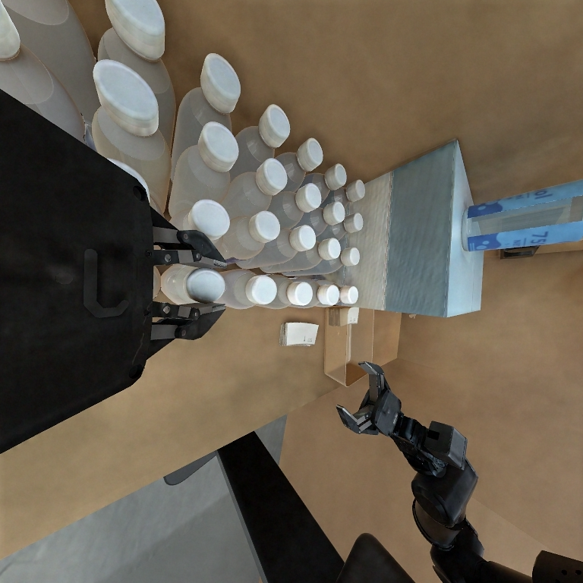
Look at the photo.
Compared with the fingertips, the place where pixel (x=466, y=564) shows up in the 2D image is lower.
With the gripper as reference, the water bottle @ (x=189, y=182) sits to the left.
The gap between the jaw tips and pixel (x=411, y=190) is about 326 mm.
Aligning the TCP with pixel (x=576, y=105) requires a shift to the right.
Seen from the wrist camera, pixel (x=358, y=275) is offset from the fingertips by 185 mm right.
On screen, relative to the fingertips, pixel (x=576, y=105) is higher.
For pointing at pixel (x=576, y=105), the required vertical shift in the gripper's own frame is up.
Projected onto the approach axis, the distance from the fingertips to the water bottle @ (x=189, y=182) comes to 19 mm.
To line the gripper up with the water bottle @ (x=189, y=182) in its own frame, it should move 37 mm left and 112 mm up.
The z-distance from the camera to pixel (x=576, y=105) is 184 mm.
